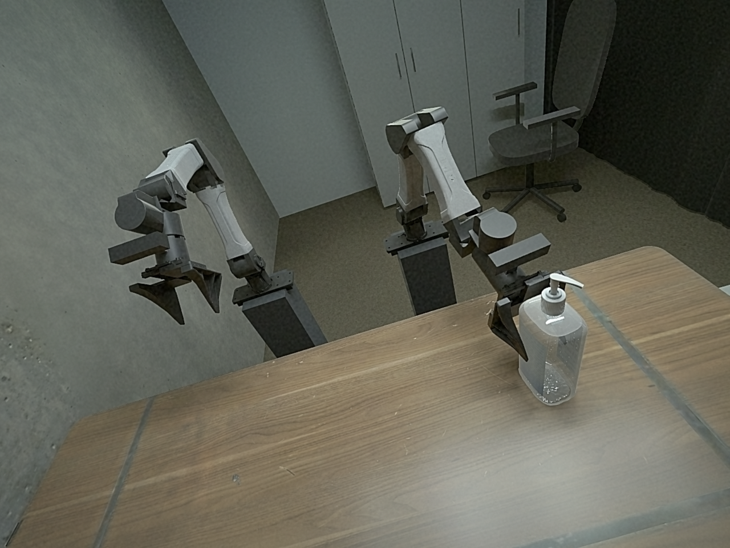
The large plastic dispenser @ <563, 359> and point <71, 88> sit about 175.9 cm from each other.
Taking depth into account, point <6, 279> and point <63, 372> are 26.6 cm apart.
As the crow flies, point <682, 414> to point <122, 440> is 109.9 cm.
